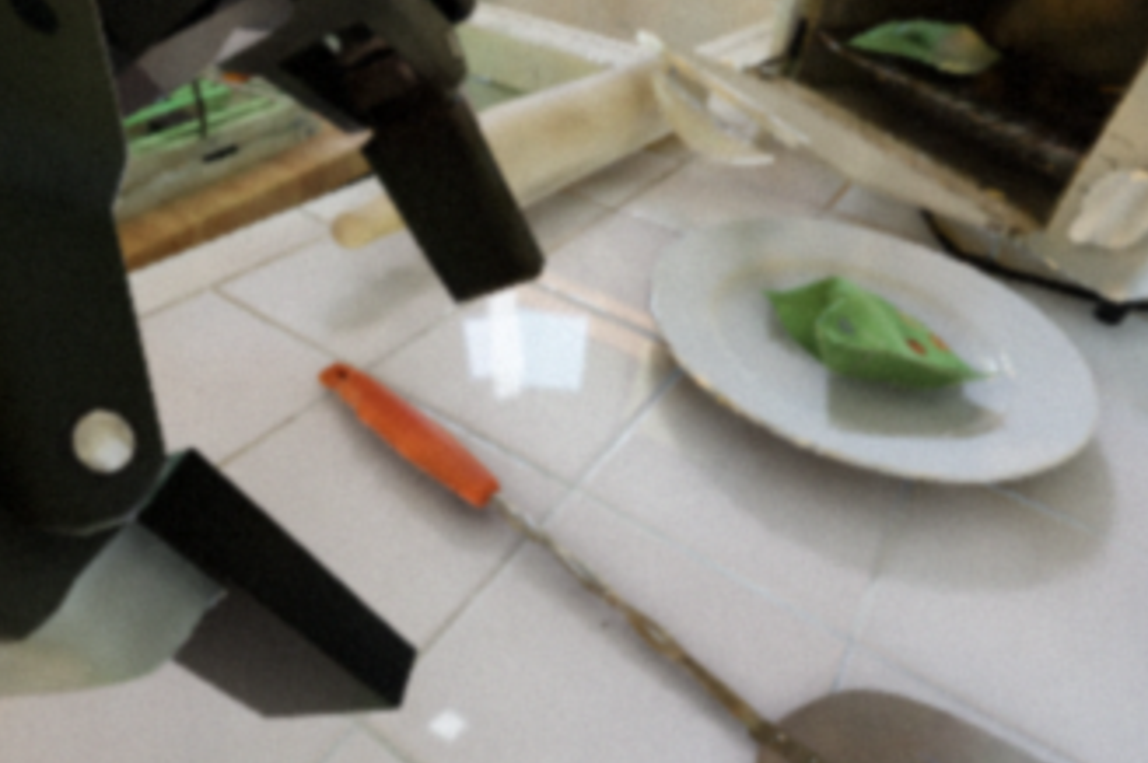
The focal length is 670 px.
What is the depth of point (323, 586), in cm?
7.0
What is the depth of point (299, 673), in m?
0.072
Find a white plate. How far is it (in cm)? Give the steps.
Location: (1041, 432)
Edge pixels: (651, 276), (1094, 424)
Size in the image = √((1094 − 651)² + (424 − 276)²) = 467 px
True size ≈ 20.4 cm
Distance = focal length × true size ÷ size in the image = 670 × 20.4 ÷ 467 = 29.3 cm
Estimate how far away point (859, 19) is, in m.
0.566
